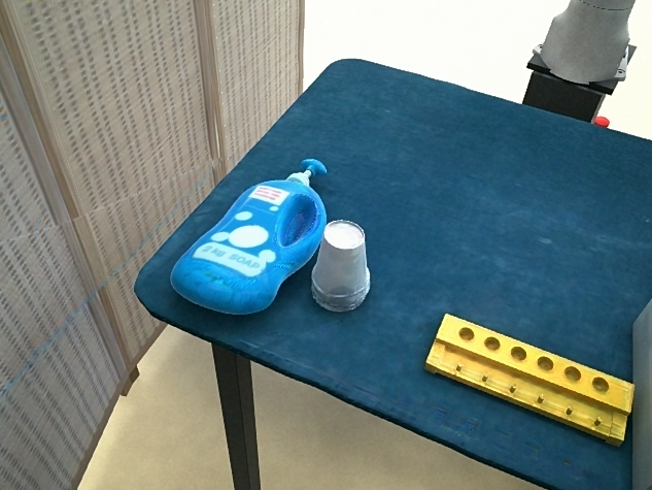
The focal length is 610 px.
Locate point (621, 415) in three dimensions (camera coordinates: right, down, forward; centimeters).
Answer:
(32.8, 18.8, 67.5)

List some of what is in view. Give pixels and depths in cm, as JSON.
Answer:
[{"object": "blue pump bottle", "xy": [281, 242], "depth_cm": 78.1}, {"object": "yellow rack", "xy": [480, 357], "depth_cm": 71.5}]

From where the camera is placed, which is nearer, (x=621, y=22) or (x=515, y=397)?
(x=515, y=397)

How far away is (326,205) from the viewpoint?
0.911 m

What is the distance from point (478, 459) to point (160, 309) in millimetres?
418

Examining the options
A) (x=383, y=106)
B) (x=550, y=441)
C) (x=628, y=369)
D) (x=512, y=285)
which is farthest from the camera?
(x=383, y=106)

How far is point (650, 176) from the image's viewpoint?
3.260 ft

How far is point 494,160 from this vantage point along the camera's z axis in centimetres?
100.5

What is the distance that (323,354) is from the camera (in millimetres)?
730

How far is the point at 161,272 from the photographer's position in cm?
80.6

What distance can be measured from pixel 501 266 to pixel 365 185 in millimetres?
243

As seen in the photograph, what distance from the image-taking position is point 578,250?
0.870 m

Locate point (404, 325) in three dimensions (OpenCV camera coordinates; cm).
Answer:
(9.8, 10.1, 76.5)

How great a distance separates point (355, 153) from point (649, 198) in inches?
18.40

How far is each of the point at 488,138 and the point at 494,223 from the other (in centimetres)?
21.1

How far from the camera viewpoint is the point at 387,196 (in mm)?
931

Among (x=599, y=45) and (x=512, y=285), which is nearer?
(x=512, y=285)

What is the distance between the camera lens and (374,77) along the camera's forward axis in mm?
1165
